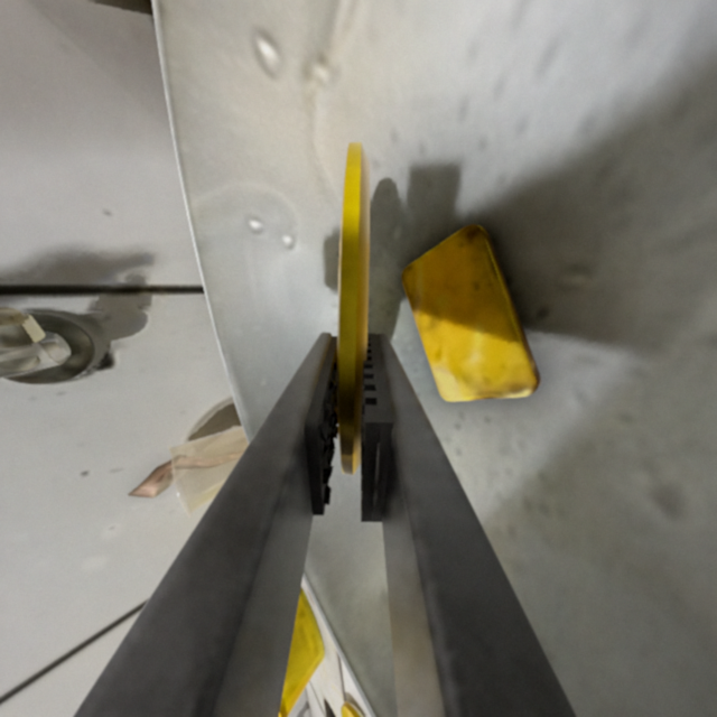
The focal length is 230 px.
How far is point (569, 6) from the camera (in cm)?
7.0
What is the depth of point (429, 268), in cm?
14.9
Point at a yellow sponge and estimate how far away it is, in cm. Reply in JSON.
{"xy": [466, 285], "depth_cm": 13.4}
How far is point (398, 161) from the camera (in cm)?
13.2
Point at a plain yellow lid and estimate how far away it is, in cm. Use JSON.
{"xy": [355, 334], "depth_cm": 4.7}
